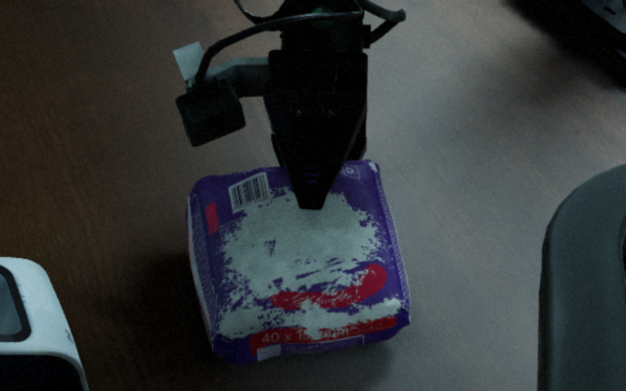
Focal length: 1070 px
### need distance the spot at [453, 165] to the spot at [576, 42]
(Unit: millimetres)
253 millimetres

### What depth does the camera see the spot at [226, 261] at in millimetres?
674 millimetres

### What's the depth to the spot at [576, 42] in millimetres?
1028 millimetres

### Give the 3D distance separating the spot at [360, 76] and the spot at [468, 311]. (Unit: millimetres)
174 millimetres

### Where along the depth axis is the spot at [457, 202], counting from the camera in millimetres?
818 millimetres

